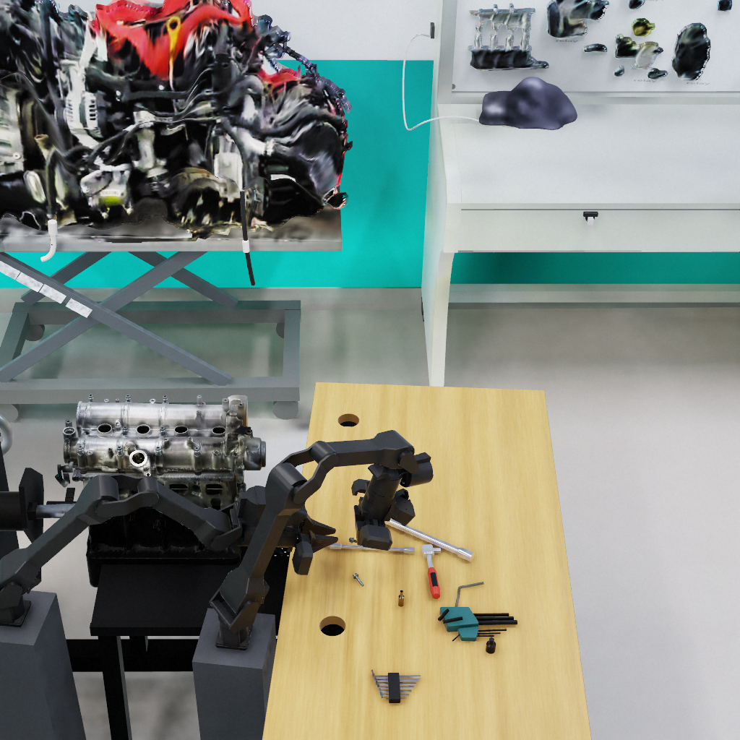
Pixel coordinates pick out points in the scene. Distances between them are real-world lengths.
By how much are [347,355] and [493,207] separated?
42.16 inches

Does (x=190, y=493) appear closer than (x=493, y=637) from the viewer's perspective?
No

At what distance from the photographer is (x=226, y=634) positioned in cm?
235.7

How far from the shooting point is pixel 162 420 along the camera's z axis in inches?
103.69

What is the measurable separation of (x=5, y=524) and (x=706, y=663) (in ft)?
6.302

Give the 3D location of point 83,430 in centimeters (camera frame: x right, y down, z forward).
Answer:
(-62.7, 13.2, 262.9)

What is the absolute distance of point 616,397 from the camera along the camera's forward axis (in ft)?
14.062

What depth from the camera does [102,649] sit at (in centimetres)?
263.4

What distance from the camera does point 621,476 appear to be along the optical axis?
3950 mm

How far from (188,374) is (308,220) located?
0.888 meters

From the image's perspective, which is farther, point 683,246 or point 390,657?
point 683,246

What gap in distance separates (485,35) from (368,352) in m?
1.249

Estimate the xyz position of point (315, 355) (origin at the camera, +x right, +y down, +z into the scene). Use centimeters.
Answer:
(-20.2, -5.2, 445.8)

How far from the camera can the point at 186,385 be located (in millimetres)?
4057

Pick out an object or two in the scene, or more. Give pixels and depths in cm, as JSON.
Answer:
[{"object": "teal allen key holder", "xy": [457, 617], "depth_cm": 242.7}, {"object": "engine component", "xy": [220, 448], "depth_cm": 257.3}]

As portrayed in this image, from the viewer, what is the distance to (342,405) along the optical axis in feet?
9.867

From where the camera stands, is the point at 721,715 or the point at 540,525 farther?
the point at 721,715

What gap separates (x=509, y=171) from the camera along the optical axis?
3.643 meters
